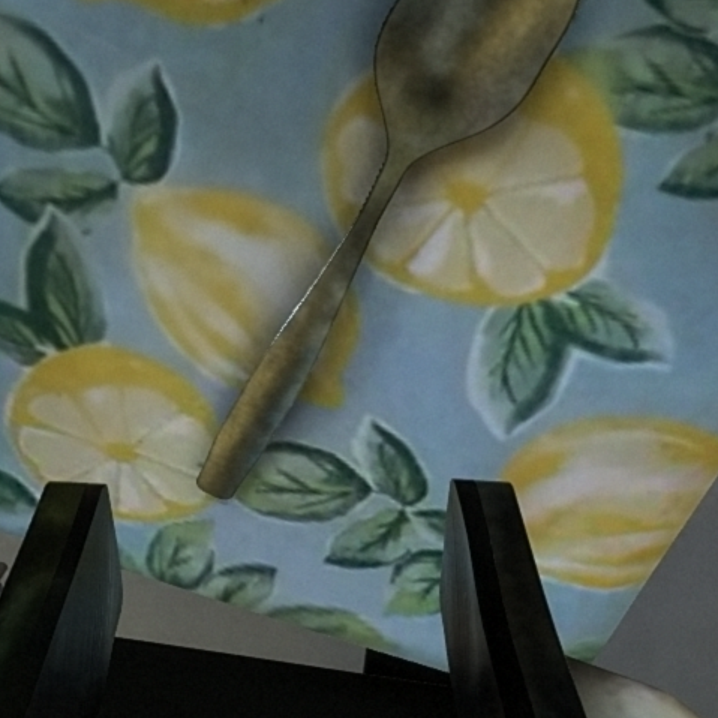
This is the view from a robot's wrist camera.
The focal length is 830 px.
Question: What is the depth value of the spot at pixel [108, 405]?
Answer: Roughly 27.7 centimetres

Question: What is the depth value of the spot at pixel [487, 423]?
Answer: Roughly 26.2 centimetres

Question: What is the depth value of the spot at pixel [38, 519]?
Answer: Roughly 9.3 centimetres

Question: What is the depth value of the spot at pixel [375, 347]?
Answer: Roughly 25.2 centimetres

